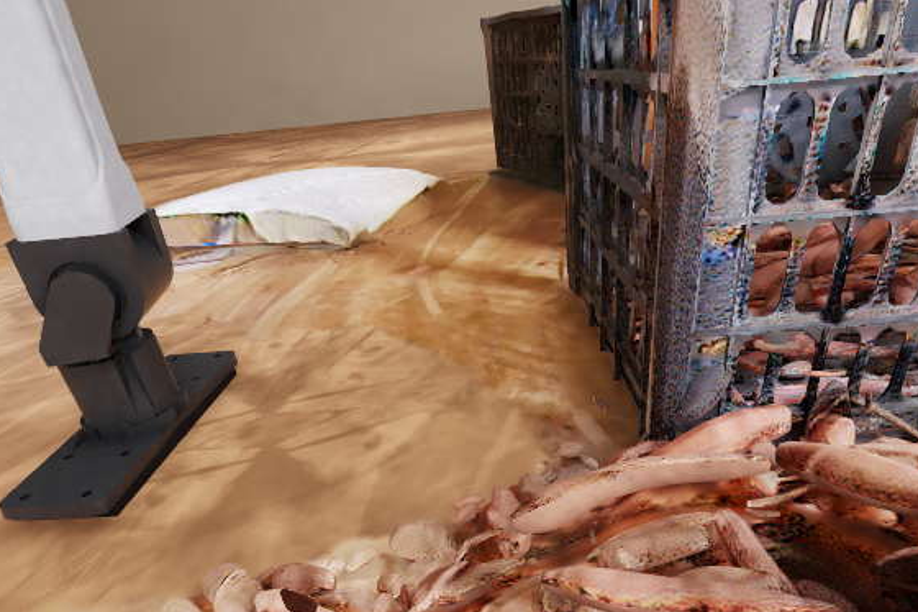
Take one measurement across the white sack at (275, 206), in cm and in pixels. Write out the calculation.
Actual size ≈ 47.9 cm
Edge pixels: (160, 206), (447, 206)
Apparent size = 447 − 160 = 287 px
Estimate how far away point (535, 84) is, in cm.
103.6
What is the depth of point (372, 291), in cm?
66.6
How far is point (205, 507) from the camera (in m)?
0.356
